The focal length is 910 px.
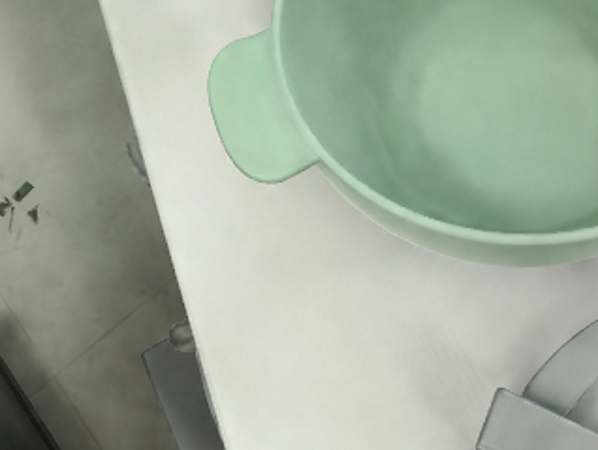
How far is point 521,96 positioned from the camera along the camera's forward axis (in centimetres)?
25.7

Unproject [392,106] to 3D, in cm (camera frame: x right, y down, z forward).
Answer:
(2.7, -3.4, 26.2)

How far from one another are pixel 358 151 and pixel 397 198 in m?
0.018

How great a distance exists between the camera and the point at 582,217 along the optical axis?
242 mm

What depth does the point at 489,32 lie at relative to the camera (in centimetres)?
26.5

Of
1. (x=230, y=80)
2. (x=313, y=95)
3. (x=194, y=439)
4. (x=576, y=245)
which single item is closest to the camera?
(x=576, y=245)

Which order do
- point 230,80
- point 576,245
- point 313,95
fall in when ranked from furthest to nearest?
1. point 313,95
2. point 230,80
3. point 576,245

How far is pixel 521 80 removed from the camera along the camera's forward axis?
0.848ft

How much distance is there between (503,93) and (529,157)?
21 mm

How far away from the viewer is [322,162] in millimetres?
209

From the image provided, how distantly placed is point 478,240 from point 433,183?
0.187ft

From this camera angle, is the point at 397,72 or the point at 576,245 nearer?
the point at 576,245

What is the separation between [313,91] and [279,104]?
0.109 feet

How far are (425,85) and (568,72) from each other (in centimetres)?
4.0

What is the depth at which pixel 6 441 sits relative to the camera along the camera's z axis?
1.137 meters

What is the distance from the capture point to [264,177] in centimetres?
21.2

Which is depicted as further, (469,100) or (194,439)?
(194,439)

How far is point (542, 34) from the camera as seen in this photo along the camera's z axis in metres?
0.262

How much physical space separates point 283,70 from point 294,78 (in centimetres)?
1.7

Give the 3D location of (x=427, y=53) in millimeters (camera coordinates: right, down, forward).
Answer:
(38, -50, 266)

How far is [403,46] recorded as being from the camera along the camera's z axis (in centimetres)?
26.8

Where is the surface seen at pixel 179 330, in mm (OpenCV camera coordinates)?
(-42, 37, 323)
